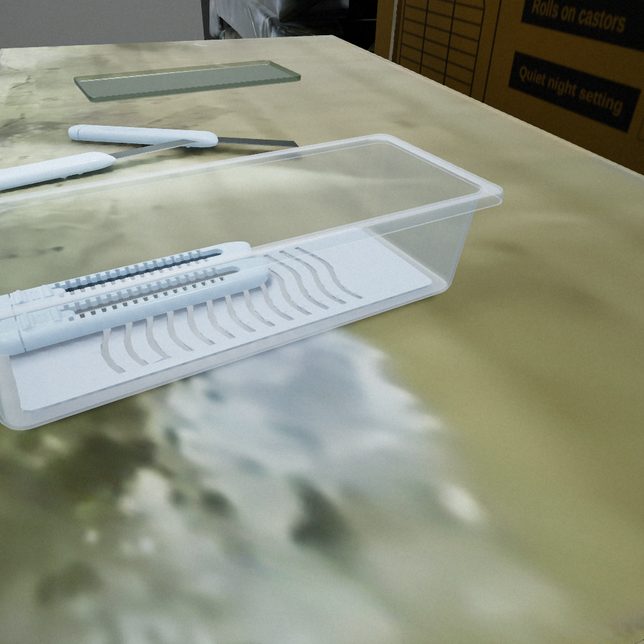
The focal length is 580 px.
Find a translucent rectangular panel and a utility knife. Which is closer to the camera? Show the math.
Translucent rectangular panel: at (184, 80), depth ≈ 78.3 cm
Utility knife: at (61, 163), depth ≈ 48.4 cm
Compare the depths: 48.4 < 78.3
Closer to the camera: utility knife
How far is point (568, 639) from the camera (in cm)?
18.6
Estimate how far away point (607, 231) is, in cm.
43.1
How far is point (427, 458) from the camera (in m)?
0.246
